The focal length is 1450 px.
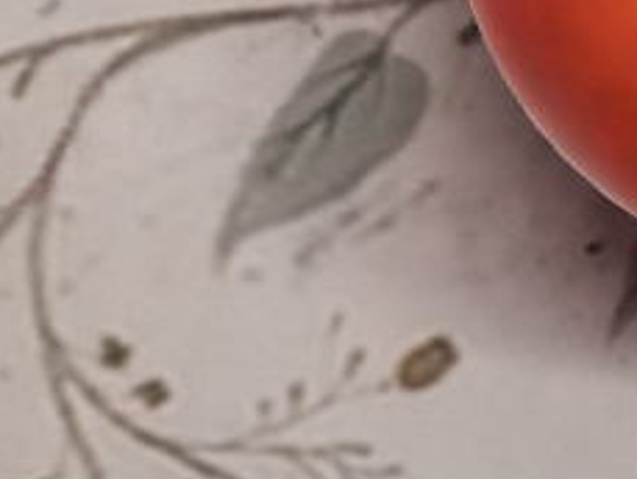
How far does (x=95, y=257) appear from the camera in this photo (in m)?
0.16

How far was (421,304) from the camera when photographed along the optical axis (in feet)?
0.56

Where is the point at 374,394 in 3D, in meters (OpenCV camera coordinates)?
(0.007, 0.018, 0.172)

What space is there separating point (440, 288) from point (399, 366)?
0.036 feet

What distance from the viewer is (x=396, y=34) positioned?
0.520 ft

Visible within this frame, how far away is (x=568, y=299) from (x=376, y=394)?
26 millimetres

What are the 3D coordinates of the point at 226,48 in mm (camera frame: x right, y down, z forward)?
(-10, -20, 157)

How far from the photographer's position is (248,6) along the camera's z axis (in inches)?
6.13

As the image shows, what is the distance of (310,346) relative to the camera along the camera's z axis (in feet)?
0.56

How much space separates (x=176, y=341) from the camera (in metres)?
0.17

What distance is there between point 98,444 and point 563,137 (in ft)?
0.25

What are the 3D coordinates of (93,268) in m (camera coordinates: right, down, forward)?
(-0.025, 0.003, 0.163)

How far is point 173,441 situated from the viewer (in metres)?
0.17

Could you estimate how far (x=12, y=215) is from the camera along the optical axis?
0.526ft

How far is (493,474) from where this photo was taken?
178mm
